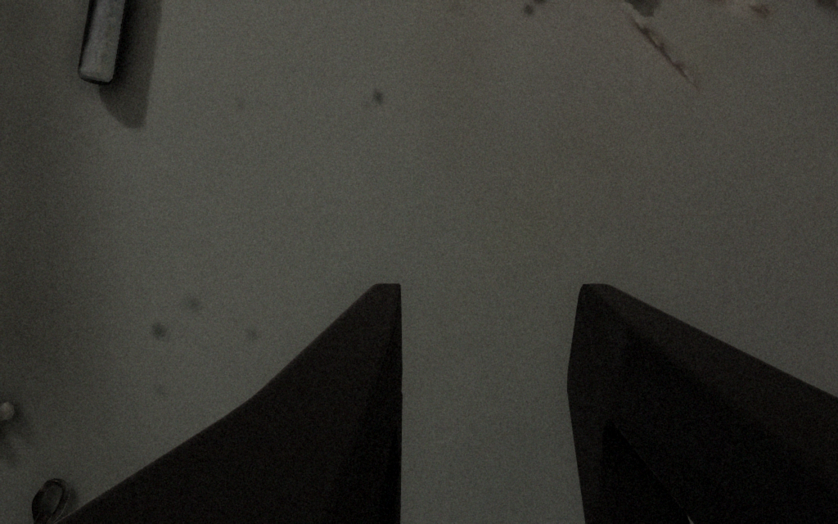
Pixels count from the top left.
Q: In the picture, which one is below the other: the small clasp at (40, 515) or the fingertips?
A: In the picture, the small clasp at (40, 515) is below the fingertips.
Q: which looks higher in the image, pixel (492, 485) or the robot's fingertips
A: In the image, the robot's fingertips appear higher than pixel (492, 485).
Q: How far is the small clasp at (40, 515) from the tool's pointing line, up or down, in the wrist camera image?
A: Target offset 6.9 cm down.
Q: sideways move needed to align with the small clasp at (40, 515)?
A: About 8.2 cm to the left.
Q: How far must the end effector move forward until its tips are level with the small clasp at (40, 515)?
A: 3.1 cm.
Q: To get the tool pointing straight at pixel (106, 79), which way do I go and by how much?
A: Shift it 7.1 cm to the left and 0.3 cm up.
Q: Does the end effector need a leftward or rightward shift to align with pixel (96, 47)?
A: For pixel (96, 47), it's left.
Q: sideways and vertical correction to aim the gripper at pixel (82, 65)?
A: Correction is 7.5 cm to the left and 0.6 cm up.
